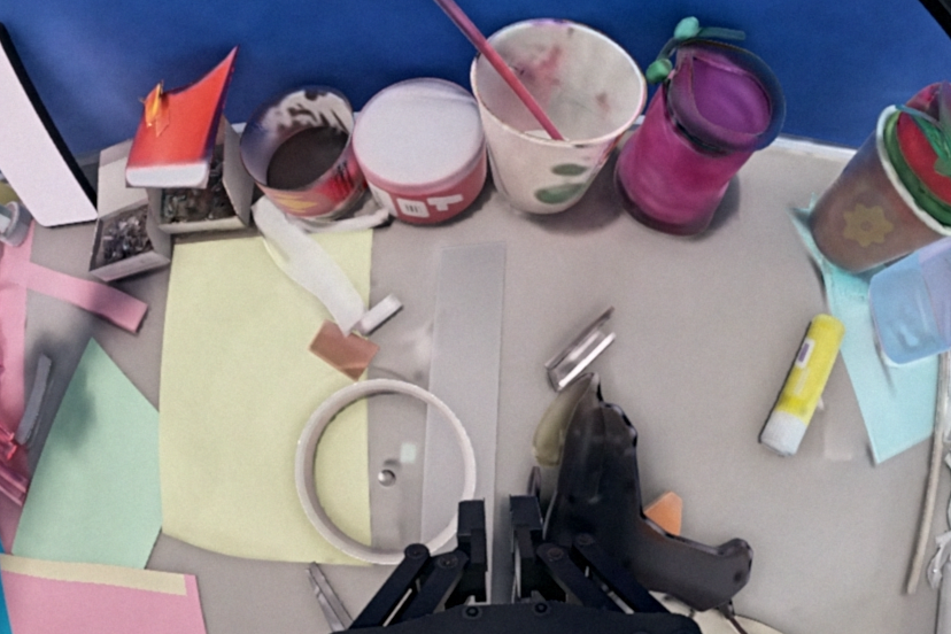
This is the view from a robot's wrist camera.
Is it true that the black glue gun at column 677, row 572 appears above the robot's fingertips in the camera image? No
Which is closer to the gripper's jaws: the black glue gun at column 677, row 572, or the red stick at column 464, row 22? The black glue gun
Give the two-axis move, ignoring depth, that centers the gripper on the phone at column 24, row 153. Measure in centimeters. Left: 28.7 cm, up: 14.5 cm
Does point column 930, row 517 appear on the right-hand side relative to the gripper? Yes
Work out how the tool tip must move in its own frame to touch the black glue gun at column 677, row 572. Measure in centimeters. Right: 8.5 cm, down: 7.2 cm, forward: 2.2 cm
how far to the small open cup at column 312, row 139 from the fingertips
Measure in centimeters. 22.4 cm
